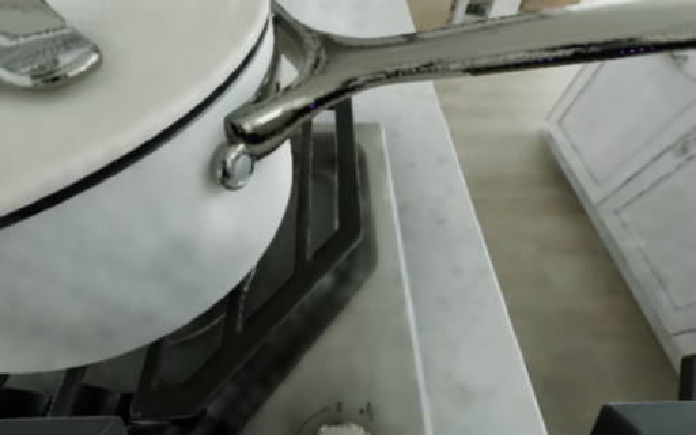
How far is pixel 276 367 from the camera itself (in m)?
0.179

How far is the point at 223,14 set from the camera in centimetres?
9.2

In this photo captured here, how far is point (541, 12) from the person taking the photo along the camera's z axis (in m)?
0.109

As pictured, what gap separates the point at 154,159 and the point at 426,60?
0.091 metres

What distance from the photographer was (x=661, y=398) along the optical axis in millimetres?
1020

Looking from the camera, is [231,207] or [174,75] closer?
[174,75]

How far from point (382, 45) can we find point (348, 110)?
0.467 feet

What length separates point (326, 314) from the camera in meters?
0.197

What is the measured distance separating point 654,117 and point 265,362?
1451mm

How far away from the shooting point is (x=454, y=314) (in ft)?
0.690

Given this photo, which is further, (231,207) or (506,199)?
(506,199)

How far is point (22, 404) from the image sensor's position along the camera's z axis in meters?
0.149

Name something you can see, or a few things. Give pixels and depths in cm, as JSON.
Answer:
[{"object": "black stove grate", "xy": [190, 416], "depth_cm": 14.1}]

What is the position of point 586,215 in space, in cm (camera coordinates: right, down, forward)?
(111.4, -1.0, 142.1)

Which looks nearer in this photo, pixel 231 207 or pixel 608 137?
pixel 231 207

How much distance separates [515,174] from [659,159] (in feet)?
1.842

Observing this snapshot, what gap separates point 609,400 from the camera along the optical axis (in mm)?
1012

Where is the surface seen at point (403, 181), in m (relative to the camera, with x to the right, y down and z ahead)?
(0.049, -0.032, 0.274)
